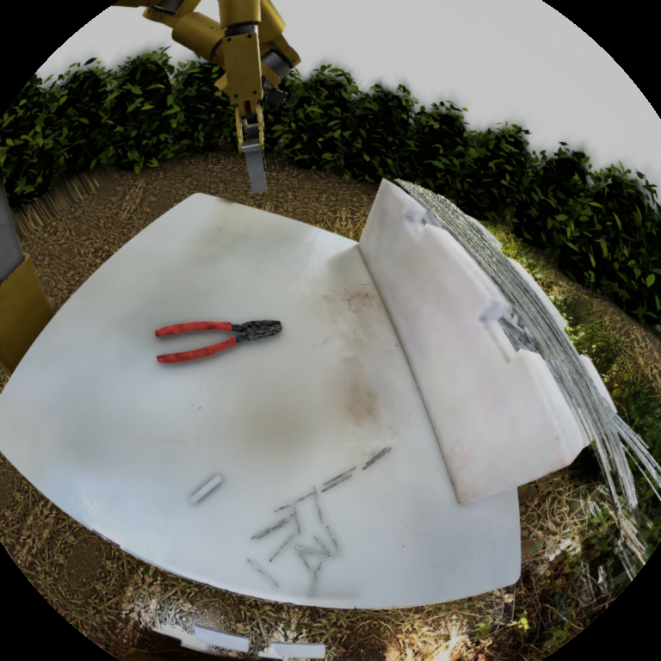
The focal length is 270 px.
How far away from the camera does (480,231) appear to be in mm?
546

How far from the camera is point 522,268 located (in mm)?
526

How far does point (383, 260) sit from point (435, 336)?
23.4 cm

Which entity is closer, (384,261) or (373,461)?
(373,461)

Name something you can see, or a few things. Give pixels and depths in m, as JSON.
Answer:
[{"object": "red handled pliers", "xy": [249, 331], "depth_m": 0.383}]

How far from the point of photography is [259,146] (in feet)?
0.875

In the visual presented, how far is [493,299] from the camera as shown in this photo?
1.012 ft

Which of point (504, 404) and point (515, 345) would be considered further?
point (515, 345)

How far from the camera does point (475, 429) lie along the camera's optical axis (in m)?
0.310

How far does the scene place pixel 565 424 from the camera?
207 mm

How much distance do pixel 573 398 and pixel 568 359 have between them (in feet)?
0.269

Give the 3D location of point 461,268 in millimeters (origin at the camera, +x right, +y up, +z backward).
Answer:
(191, 89, -354)

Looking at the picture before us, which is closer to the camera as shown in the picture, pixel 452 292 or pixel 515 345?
pixel 452 292

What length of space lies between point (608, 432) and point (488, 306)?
0.275 m

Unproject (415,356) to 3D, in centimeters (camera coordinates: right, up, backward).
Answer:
(14.7, -4.6, -45.2)

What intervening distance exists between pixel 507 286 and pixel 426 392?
22.1 cm

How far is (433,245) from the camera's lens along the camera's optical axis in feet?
1.357

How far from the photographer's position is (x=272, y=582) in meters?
0.191
